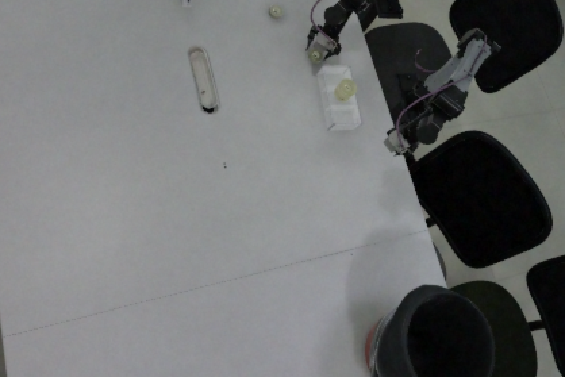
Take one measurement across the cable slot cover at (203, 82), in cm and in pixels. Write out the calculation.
Physical size ≈ 18.8 cm
Opposite edges: (196, 51), (210, 108)
Apparent size = √((210 − 196)² + (108 − 51)²) = 59 px
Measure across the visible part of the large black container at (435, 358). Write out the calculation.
Physical size ≈ 36.0 cm
Opposite edges: (366, 342), (494, 346)
Apparent size = √((494 − 366)² + (346 − 342)²) = 128 px
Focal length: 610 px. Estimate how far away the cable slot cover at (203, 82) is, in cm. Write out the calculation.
Depth = focal length × physical size ÷ apparent size = 610 × 18.8 ÷ 59 = 194.4 cm
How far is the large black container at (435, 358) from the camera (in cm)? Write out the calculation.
Depth = focal length × physical size ÷ apparent size = 610 × 36.0 ÷ 128 = 171.6 cm
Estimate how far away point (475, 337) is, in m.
1.650
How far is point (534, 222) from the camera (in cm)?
199.4
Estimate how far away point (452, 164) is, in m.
2.123
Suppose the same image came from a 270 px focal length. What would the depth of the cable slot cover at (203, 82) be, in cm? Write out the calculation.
Depth = focal length × physical size ÷ apparent size = 270 × 18.8 ÷ 59 = 86.0 cm
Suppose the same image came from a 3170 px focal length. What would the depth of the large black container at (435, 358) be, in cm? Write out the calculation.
Depth = focal length × physical size ÷ apparent size = 3170 × 36.0 ÷ 128 = 891.6 cm
